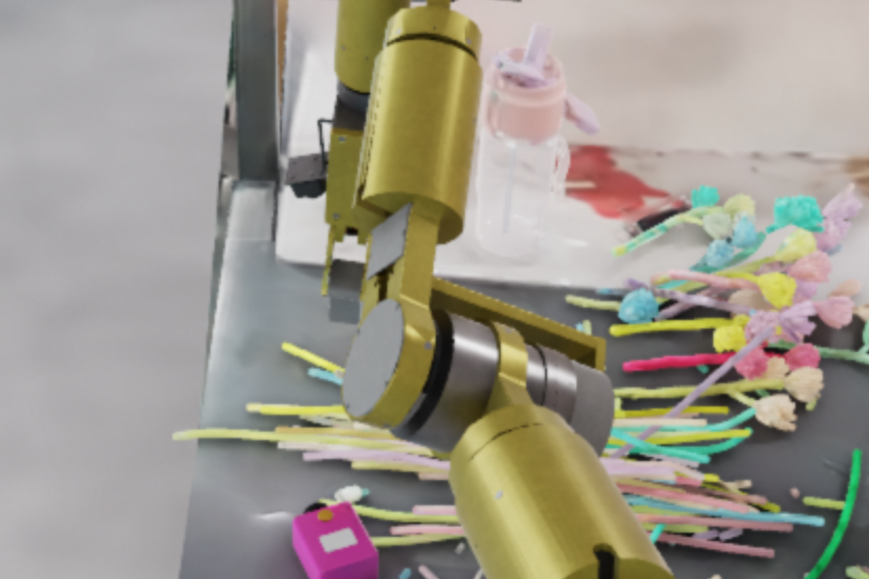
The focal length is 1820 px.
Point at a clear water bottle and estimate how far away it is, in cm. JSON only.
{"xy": [506, 211], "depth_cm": 163.1}
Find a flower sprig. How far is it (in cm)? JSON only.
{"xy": [806, 390], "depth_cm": 155.8}
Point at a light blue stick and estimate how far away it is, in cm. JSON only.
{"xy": [752, 516], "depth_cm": 145.3}
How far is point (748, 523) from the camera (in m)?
1.456
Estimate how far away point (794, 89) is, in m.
1.753
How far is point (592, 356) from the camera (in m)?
1.094
